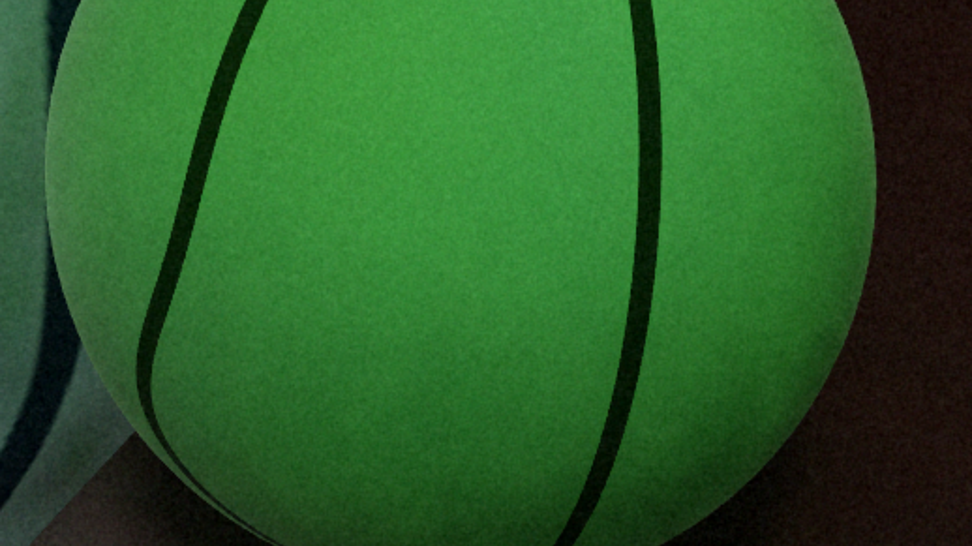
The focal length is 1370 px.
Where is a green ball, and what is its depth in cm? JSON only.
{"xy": [426, 196], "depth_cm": 16.9}
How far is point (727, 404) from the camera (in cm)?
19.5
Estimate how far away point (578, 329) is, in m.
0.177
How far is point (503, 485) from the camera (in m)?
0.188
